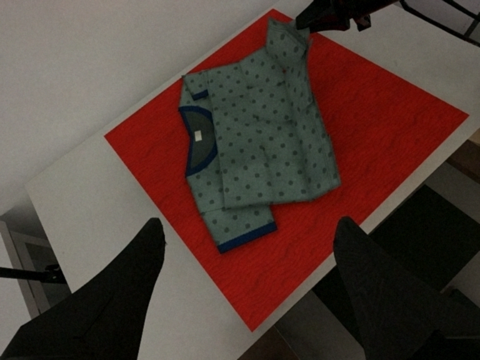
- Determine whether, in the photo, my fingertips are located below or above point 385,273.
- Above.
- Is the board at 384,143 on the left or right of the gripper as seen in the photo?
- Right.
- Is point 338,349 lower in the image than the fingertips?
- Yes.
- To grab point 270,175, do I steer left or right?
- Right.
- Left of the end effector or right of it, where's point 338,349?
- Right.
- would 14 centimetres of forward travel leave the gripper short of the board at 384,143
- Yes.
